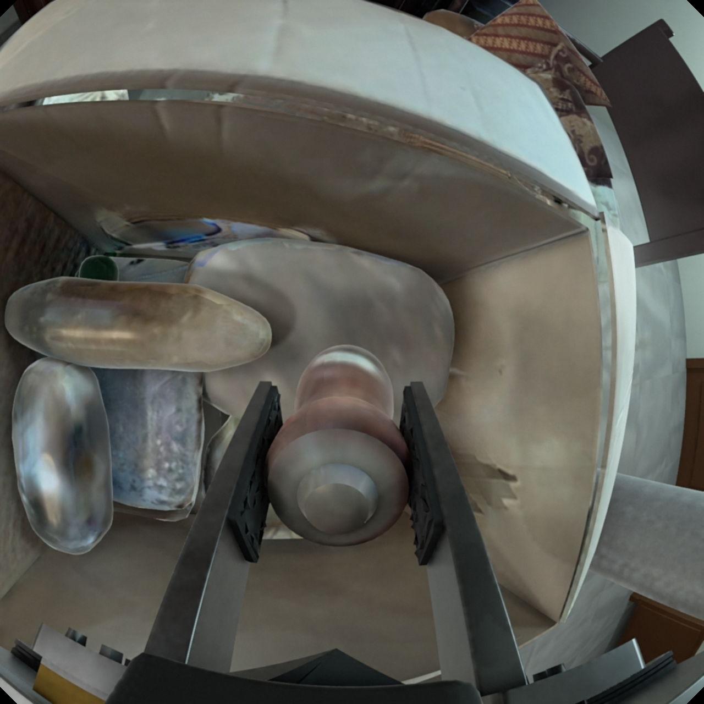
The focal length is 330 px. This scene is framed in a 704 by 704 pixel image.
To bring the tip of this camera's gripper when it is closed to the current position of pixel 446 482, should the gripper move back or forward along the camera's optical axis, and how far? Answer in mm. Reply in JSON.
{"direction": "back", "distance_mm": 42}

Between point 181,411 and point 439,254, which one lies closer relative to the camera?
point 181,411

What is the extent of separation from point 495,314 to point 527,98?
0.666ft

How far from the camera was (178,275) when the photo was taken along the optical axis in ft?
0.99

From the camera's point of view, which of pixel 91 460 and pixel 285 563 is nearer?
pixel 91 460

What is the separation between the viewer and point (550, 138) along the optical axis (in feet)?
0.60

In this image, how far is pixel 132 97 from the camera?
0.67m

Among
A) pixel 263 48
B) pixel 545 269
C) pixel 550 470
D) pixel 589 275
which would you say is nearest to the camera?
pixel 263 48

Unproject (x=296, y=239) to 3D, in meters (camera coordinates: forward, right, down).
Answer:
(0.298, -0.052, -0.105)

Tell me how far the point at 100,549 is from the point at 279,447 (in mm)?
324

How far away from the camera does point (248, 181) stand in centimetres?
18.4

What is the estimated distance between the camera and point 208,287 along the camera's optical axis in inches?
10.43

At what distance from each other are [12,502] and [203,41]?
345 mm

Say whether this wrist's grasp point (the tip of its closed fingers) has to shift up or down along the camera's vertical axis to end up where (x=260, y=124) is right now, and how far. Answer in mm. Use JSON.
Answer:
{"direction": "up", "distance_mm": 124}

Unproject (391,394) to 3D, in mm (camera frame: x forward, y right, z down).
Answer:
(146, 17, 19)

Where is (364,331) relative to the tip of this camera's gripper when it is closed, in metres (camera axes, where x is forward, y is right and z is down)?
(0.186, 0.015, -0.038)

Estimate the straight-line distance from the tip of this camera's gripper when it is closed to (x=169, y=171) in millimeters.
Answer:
179

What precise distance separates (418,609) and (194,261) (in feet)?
1.20

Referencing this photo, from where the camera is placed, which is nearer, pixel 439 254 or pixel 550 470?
pixel 550 470

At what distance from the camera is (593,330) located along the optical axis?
0.19 m

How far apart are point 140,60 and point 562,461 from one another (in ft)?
1.18

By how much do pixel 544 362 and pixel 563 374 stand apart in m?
0.02

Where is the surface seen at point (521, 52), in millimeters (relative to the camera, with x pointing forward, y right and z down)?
(457, 372, -659)

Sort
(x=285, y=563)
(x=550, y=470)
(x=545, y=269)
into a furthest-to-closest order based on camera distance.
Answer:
(x=285, y=563)
(x=545, y=269)
(x=550, y=470)

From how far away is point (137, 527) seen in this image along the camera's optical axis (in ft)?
0.95

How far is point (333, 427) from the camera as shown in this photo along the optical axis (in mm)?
76

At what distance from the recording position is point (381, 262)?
0.31 meters
